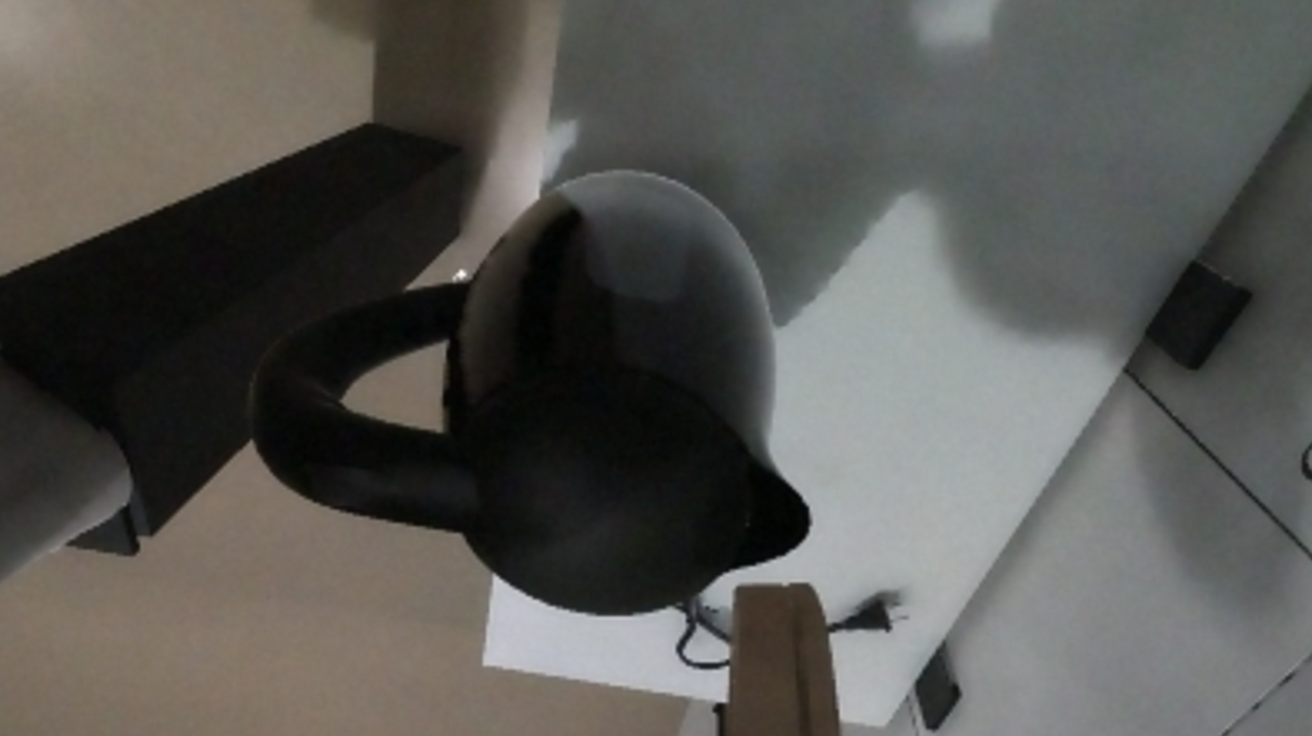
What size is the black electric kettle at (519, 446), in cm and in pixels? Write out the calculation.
Physical size: about 17.7 cm
Edge pixels: (374, 519), (771, 320)
Apparent size = sqrt((771 - 374)^2 + (519 - 320)^2) = 444 px
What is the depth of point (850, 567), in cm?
58.1
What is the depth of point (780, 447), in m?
0.509
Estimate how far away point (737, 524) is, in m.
0.257
